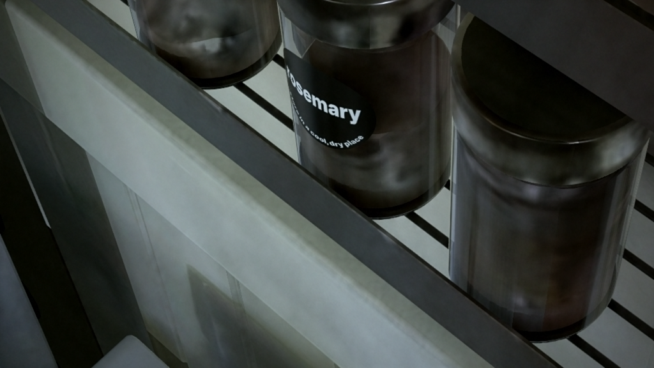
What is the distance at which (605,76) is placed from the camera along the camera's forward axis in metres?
0.25

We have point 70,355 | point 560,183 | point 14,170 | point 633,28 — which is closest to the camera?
point 633,28

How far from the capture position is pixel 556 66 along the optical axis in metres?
0.26

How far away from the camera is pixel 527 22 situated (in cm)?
25.9

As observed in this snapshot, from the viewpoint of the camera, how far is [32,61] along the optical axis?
737mm

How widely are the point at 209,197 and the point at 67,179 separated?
26.5 centimetres

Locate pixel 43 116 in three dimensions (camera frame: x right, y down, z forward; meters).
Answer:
(-0.169, -0.040, 0.854)

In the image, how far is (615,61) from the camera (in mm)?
248

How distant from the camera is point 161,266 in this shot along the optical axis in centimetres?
88.5

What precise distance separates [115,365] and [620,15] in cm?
59.4

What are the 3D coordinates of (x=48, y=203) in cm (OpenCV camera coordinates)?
(-19.4, 1.4, 99.4)

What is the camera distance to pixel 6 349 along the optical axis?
0.89 meters

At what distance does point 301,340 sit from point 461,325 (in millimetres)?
412

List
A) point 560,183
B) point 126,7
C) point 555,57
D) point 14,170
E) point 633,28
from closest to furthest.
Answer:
point 633,28
point 555,57
point 560,183
point 126,7
point 14,170

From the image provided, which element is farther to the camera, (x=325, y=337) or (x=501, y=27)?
(x=325, y=337)

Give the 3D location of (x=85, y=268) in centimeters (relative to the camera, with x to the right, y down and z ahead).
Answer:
(-17.6, 6.2, 104.3)

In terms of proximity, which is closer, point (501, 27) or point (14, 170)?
point (501, 27)

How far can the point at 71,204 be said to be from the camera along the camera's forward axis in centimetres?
94.8

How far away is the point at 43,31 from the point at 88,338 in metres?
0.55

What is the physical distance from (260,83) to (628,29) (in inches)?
13.84

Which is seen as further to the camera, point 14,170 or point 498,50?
point 14,170

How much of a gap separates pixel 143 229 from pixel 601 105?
59.6 centimetres

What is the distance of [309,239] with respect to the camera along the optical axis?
2.044 feet
